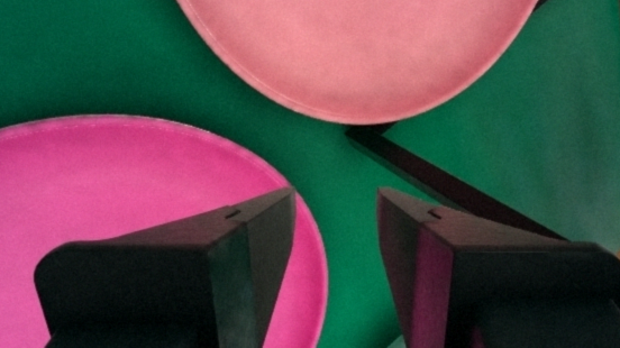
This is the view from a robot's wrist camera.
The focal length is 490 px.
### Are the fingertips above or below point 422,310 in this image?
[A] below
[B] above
[B] above

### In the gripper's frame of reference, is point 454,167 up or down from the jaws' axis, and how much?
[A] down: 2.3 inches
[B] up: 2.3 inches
[A] down: 2.3 inches

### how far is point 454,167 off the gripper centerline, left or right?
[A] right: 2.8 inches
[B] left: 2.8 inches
[A] right: 2.8 inches

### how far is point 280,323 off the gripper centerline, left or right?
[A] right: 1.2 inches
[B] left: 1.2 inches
[B] left: 1.2 inches

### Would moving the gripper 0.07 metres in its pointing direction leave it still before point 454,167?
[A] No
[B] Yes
[B] Yes

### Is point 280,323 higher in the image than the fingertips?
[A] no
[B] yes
[A] no

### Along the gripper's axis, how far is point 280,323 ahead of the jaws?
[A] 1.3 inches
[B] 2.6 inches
[B] 2.6 inches

